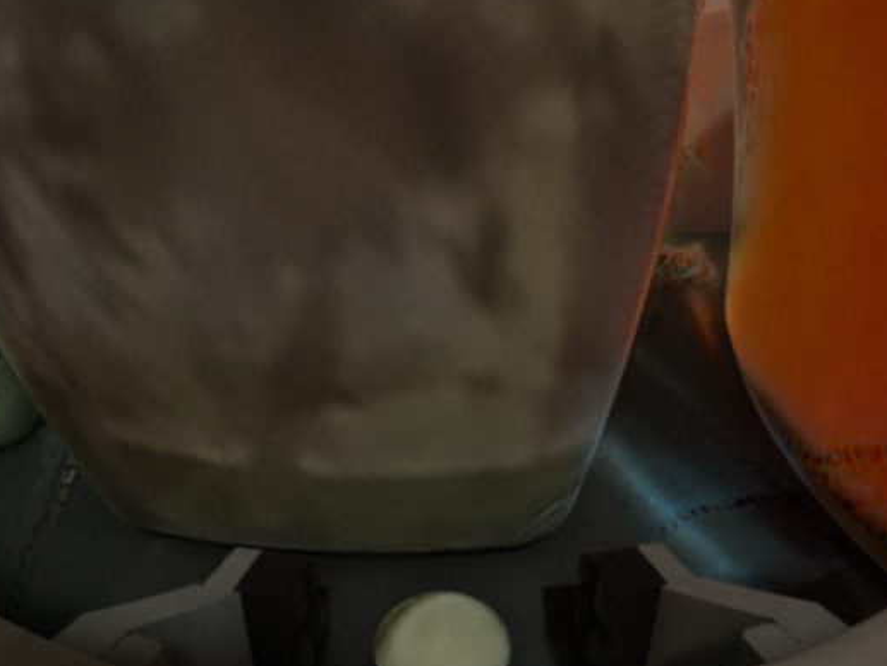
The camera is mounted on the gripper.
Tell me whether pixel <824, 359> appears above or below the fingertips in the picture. Above.
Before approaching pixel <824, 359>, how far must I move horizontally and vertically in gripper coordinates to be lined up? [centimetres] Right 8.6 centimetres / up 3.8 centimetres.
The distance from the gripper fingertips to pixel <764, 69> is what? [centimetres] Approximately 13.7 centimetres.
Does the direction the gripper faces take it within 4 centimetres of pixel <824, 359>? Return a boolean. False
